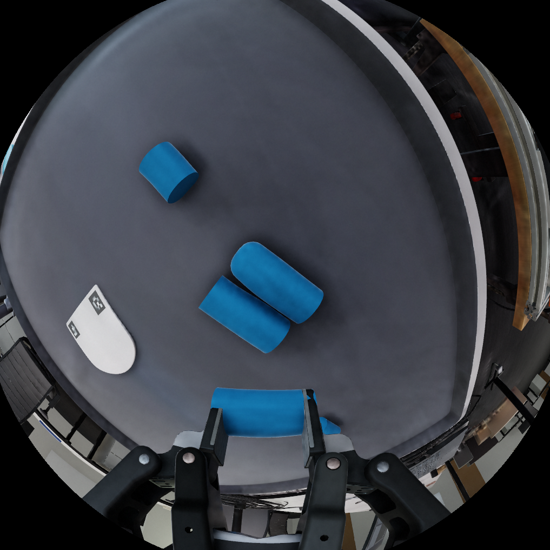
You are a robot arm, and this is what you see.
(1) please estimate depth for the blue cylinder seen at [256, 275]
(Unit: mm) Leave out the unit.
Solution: 119
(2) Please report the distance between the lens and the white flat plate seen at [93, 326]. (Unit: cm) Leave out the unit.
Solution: 15.8
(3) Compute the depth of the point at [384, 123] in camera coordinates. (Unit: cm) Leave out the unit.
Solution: 10.6
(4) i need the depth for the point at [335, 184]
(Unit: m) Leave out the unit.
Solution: 0.122
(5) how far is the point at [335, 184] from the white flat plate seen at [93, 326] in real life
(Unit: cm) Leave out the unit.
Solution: 27.1
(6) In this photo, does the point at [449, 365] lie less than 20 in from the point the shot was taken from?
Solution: yes
